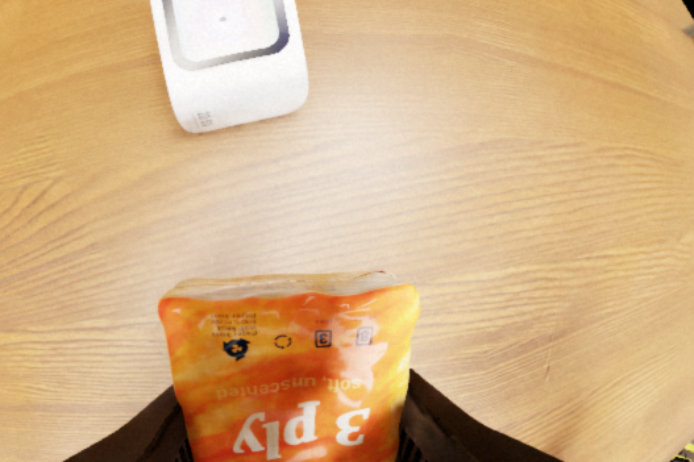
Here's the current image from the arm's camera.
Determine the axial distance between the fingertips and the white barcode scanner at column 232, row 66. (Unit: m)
approximately 0.166 m
